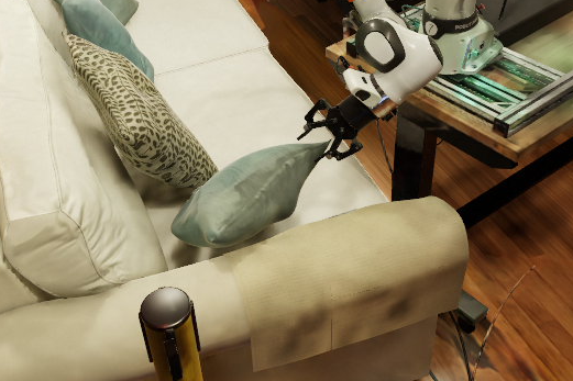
width of the beige cloth in scene: 0.28 metres
camera depth of the beige cloth: 1.47 metres
the beige cloth real-world length: 0.50 metres
depth at the sofa back cushion near (x=51, y=156): 1.48 metres
farther item, the blue pillow near (x=262, y=189) vs the belt post: The blue pillow
the patterned leaf pillow near (x=134, y=109) estimated length: 0.50 metres
